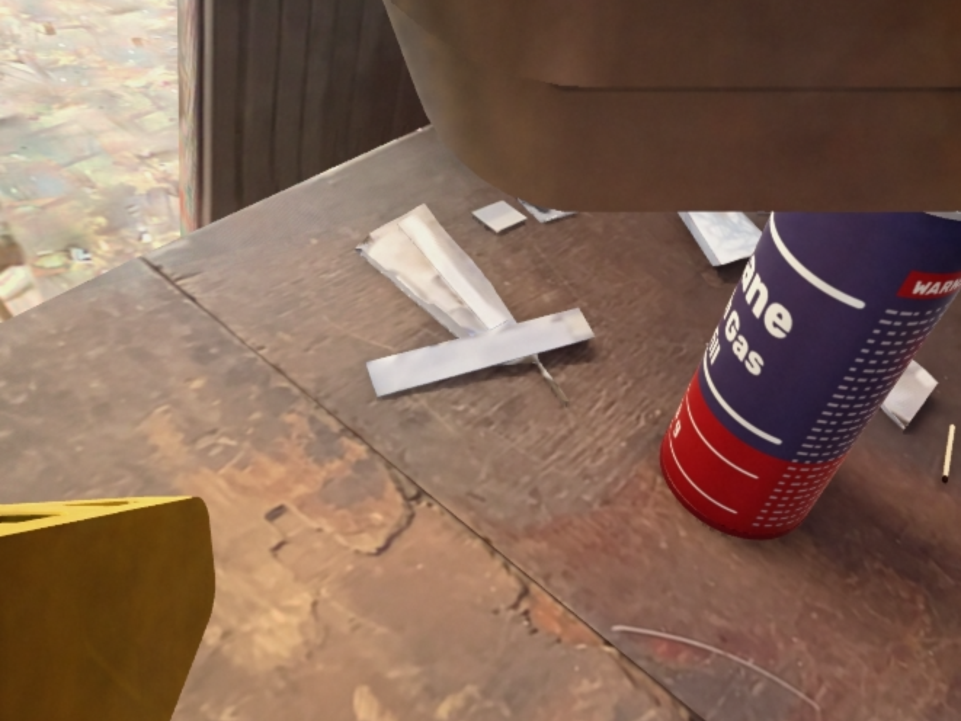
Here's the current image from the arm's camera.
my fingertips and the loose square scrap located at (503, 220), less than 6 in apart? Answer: nope
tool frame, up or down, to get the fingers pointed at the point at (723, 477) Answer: For pointing at the point at (723, 477), the required vertical shift in the gripper's frame is down.
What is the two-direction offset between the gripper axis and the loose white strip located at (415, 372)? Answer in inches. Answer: Move the gripper 2.5 in to the left and 2.9 in down.
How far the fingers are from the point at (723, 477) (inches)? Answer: roughly 10.1 in
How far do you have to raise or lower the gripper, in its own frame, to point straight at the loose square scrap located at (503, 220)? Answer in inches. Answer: For the arm to point straight at the loose square scrap located at (503, 220), its up/down shift in the gripper frame is 1.2 in down.
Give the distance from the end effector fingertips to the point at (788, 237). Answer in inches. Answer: It measures 8.3 in.
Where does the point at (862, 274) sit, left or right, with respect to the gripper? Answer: Right, no doubt.
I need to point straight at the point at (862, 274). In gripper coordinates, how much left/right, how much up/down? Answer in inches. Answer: The alignment correction needed for the point at (862, 274) in the gripper's frame is 3.3 in to the right and 0.5 in down.
